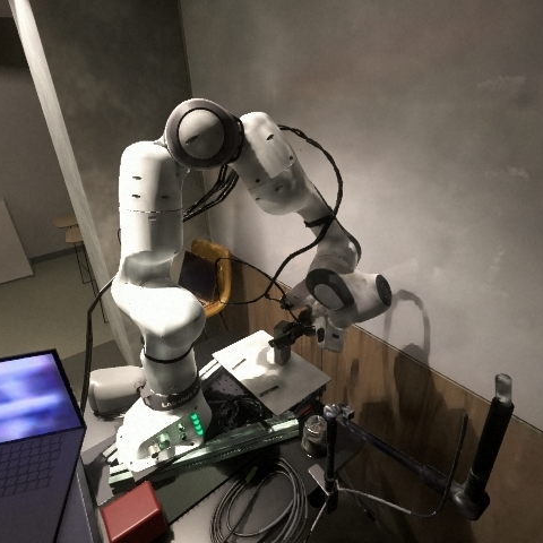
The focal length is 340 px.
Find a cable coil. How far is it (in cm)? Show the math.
Pixel: (295, 488)
Endpoints: (219, 499), (307, 499)
Size in pixels = 307 - 219 = 88 px
True size ≈ 18.1 cm
Distance = focal length · true size / size in pixels = 340 · 18.1 / 88 = 69.9 cm
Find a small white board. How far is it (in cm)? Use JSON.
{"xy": [239, 362], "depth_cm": 98.6}
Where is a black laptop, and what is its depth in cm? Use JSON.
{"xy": [7, 411], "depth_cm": 68.2}
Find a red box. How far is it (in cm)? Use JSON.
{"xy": [129, 518], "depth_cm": 61.1}
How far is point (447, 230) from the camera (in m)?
0.827
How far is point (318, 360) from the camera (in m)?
1.466
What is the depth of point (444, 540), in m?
1.166
